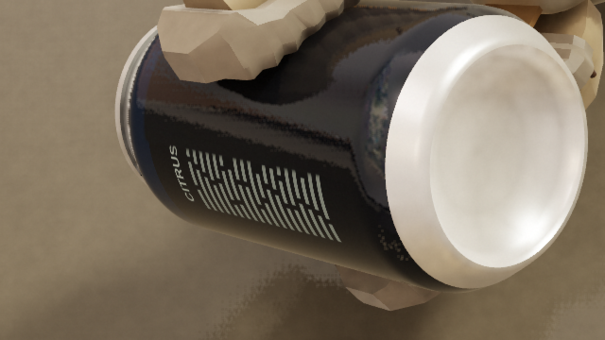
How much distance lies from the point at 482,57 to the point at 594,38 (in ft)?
0.304

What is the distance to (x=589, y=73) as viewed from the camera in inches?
14.83

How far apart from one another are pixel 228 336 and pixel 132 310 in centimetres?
3.3

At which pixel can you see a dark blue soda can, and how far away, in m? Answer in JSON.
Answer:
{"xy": [416, 110], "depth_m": 0.298}

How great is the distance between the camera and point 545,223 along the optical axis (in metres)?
0.328

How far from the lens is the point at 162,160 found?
0.365 metres

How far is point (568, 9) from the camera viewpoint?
0.392 metres

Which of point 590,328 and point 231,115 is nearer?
point 231,115

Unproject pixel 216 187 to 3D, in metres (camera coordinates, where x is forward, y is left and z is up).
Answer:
(0.350, 0.021, -0.004)

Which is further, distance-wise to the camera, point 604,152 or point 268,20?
point 604,152

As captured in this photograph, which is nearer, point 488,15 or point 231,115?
point 488,15

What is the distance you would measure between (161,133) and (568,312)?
155 millimetres

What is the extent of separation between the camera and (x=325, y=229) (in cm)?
32.3

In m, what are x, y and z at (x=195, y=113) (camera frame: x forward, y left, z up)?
(0.350, 0.026, 0.014)

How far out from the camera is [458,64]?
301mm

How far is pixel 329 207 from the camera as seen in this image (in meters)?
0.316

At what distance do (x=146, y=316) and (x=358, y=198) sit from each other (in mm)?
166

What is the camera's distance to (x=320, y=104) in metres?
0.314
